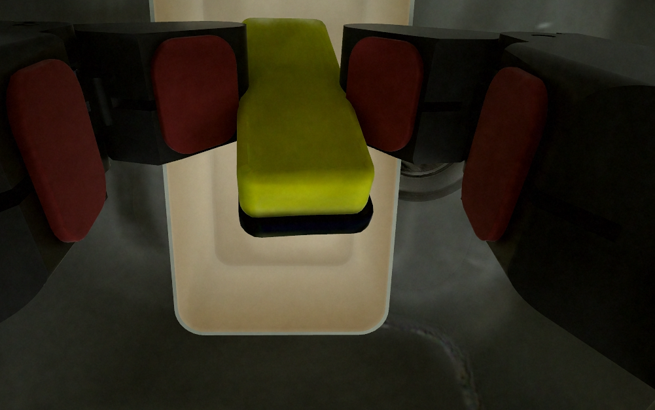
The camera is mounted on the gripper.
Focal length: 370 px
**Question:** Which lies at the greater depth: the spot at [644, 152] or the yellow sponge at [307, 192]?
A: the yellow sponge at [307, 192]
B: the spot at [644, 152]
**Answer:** A

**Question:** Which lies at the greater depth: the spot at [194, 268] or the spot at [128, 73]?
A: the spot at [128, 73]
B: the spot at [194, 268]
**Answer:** B

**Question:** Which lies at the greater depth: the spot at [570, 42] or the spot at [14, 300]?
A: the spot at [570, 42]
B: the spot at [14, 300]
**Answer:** A

